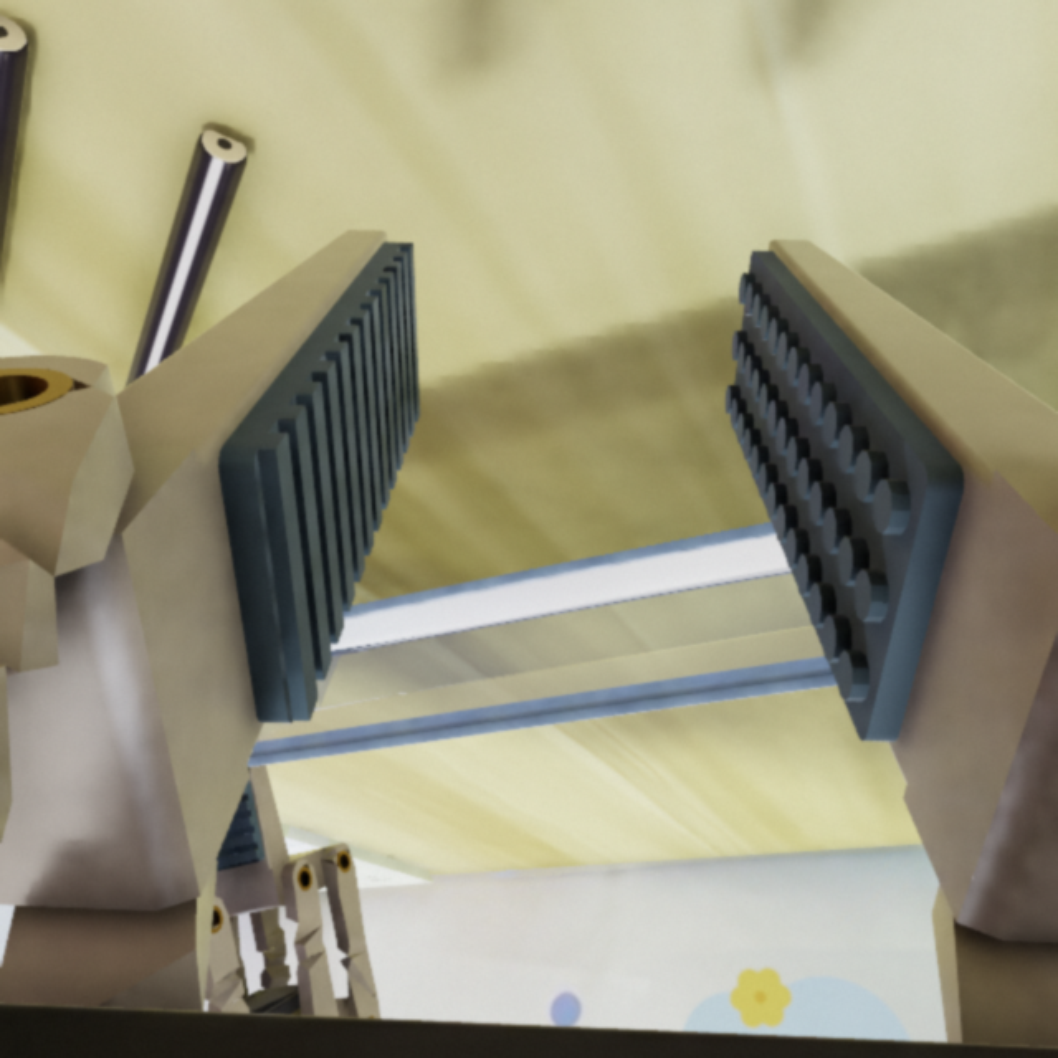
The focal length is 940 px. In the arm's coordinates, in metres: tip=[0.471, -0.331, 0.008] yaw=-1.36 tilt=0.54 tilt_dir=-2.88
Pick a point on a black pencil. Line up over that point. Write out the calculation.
Black pencil: pixel (171, 319)
Going straight down, the gripper lands at: (565, 36)
Gap right in the picture ~ -0.069 m
Gap up in the picture ~ -0.048 m
Picture right, in the arm's axes = (cos(yaw), sin(yaw)) = (cos(-1.36), sin(-1.36)) = (0.209, -0.978)
Picture up, in the arm's axes = (-sin(yaw), cos(yaw)) = (0.978, 0.209)
Move = gap right * picture right + gap up * picture up = -0.069 * (0.209, -0.978) + (-0.048) * (0.978, 0.209) = (-0.061, 0.057) m
Target = tip + move = (0.471, -0.331) + (-0.061, 0.057) = (0.410, -0.274) m
Length of the move = sqrt((-0.061)**2 + 0.057**2) = 0.083 m
Already lined up (within 0.02 m)? 0.083 >= 0.02, so no
